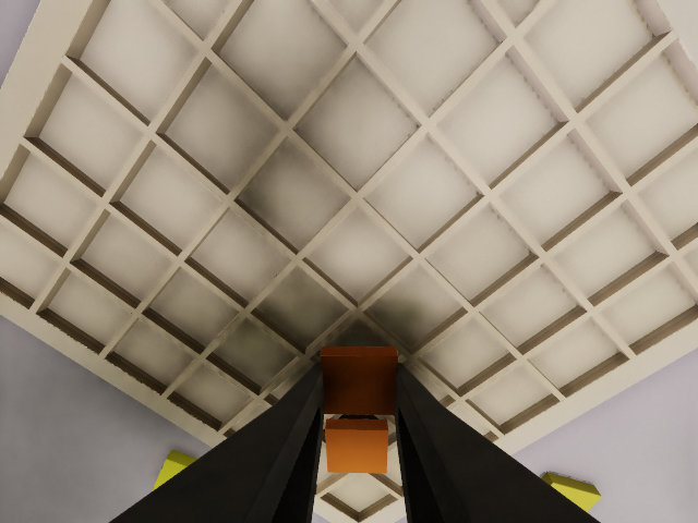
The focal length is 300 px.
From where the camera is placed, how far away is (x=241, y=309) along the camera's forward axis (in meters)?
0.11

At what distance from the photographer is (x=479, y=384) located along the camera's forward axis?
0.12 metres

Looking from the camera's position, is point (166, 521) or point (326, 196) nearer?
point (166, 521)

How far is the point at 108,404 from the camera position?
0.14 m

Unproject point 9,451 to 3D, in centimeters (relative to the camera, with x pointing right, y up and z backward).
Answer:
(-17.1, -9.6, -15.3)

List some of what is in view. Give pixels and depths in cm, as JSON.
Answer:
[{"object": "orange square tile", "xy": [368, 392], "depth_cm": 10.5}]

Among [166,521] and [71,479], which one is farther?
[71,479]

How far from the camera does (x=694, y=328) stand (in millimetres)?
108

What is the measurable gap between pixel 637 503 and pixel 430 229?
182mm

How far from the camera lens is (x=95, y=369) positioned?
0.12m

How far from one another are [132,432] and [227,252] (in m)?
0.11

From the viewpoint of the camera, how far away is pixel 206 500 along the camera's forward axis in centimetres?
4.4

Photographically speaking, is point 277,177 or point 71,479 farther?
point 71,479

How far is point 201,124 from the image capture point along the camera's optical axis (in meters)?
0.09

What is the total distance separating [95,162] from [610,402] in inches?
8.52

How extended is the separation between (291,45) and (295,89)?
1.1 centimetres

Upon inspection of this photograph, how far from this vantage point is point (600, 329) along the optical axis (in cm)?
11.5

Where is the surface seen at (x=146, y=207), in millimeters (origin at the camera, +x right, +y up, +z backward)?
(-69, 18, -104)
